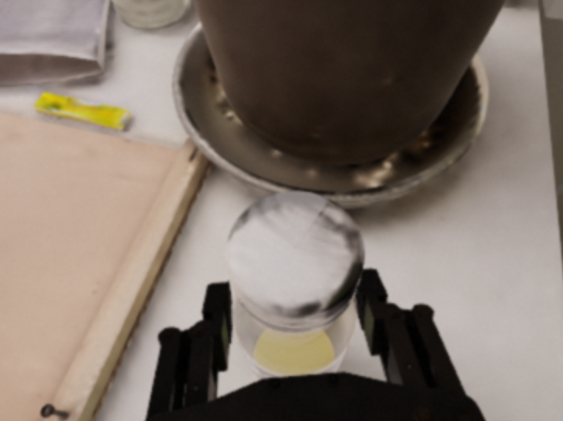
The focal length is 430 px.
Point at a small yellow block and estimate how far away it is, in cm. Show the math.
Pixel: (96, 112)
Opposite edges: (37, 101), (128, 120)
Size in the image = sqrt((128 - 37)**2 + (120 - 101)**2) = 93 px
Actual size ~ 9.1 cm
Distance = focal length * actual size / size in the image = 430 * 9.1 / 93 = 42.1 cm
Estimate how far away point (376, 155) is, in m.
0.34
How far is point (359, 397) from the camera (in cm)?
11.6
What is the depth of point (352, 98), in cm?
27.2
